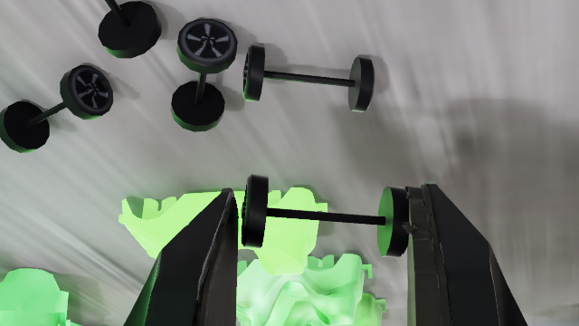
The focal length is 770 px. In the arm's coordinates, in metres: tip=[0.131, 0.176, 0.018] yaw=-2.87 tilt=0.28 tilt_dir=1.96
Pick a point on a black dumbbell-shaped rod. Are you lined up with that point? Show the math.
Black dumbbell-shaped rod: at (23, 136)
Going straight down, the gripper lands at: (322, 9)
Offset right in the picture: about -0.071 m
Offset up in the picture: about -0.032 m
Picture right, in the arm's axes = (cos(yaw), sin(yaw)) = (cos(-2.87), sin(-2.87)) = (-0.963, -0.268)
Picture up, in the arm's axes = (-sin(yaw), cos(yaw)) = (0.268, -0.963)
Move = offset right * picture right + offset up * picture up = -0.071 * (-0.963, -0.268) + (-0.032) * (0.268, -0.963) = (0.060, 0.050) m
Goal = tip + move = (0.131, 0.176) + (0.060, 0.050) = (0.191, 0.226) m
Length of the move = sqrt(0.060^2 + 0.050^2) = 0.078 m
Lined up (within 0.02 m)? 0.078 >= 0.02, so no
